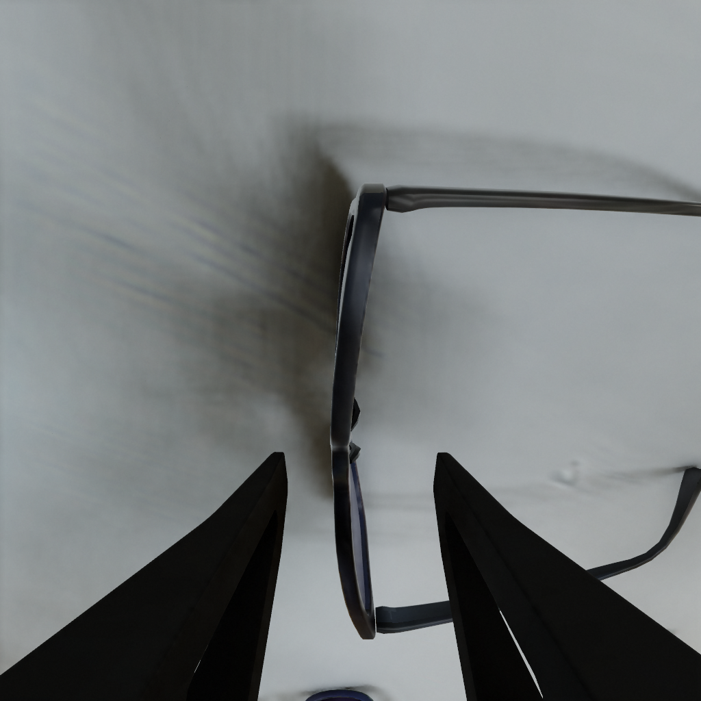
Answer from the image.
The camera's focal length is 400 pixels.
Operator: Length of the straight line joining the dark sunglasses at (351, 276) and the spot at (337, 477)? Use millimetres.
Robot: roughly 61mm
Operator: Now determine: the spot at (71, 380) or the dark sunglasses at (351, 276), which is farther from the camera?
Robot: the spot at (71, 380)
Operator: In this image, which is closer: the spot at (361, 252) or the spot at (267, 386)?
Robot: the spot at (361, 252)
